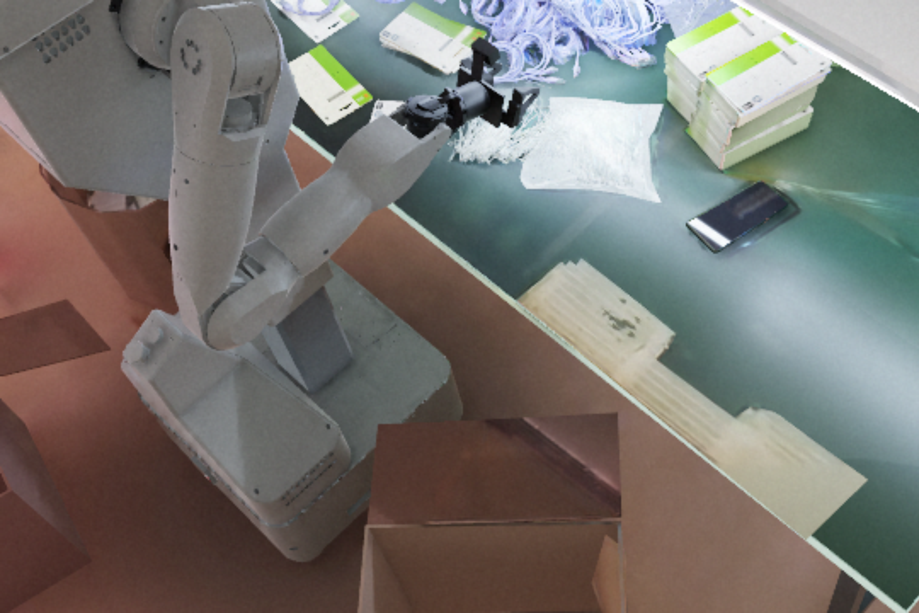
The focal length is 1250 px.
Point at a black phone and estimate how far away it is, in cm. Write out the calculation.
Position in the image: (725, 218)
Edge pixels: (699, 239), (774, 190)
Size in the image = √((774 - 699)² + (239 - 190)²) = 90 px
Actual size ≈ 16.0 cm
Depth = focal length × actual size / size in the image = 1250 × 16.0 / 90 = 222.2 cm
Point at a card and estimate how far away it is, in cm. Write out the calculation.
Position in the image: (320, 89)
Edge pixels: (306, 103), (345, 68)
Size in the image = √((345 - 306)² + (103 - 68)²) = 52 px
Actual size ≈ 10.4 cm
Depth = focal length × actual size / size in the image = 1250 × 10.4 / 52 = 250.0 cm
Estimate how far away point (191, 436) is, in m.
2.342
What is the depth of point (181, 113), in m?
1.642
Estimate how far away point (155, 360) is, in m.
2.199
